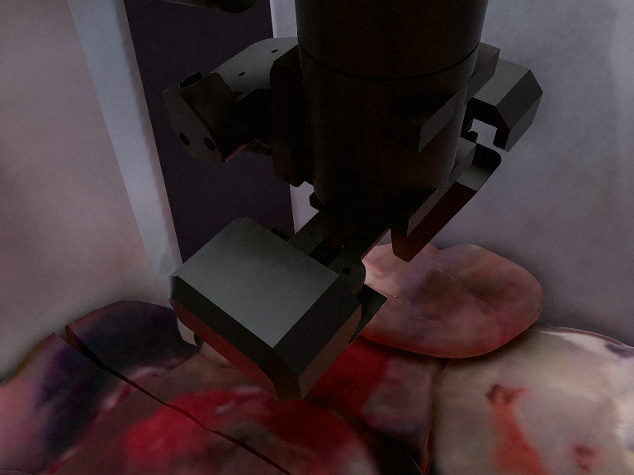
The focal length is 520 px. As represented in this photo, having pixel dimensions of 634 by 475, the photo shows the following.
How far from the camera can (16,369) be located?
0.290 meters

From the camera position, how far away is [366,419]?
0.255 m

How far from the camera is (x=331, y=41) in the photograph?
0.464ft

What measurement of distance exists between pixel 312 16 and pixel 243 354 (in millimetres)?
102

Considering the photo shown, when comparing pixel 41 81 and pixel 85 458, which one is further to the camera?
pixel 41 81

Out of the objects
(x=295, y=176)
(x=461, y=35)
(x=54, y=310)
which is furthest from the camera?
(x=54, y=310)

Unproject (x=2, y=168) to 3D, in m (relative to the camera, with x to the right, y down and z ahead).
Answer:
(-0.164, -0.036, 0.269)

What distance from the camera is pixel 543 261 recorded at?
1.031 ft

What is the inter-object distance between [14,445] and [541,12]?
1.134 ft

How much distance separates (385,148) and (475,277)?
0.174 metres

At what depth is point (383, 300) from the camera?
0.200m

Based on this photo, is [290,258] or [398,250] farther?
[398,250]

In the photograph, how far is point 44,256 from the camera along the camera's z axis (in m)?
0.296

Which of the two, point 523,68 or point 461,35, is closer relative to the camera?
point 461,35

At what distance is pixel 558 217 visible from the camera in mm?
299

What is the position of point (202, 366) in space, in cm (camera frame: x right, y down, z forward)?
(-6.7, 7.5, 30.0)

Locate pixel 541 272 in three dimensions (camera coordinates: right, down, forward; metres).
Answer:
(0.138, 0.022, 0.318)

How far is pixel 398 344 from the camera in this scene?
0.947 feet

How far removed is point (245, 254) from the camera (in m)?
0.178

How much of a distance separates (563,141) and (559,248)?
65 mm

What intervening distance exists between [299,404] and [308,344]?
12.0cm

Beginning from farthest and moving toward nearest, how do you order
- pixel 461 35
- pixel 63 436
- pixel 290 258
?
pixel 63 436
pixel 290 258
pixel 461 35

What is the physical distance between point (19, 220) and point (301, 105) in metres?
0.185
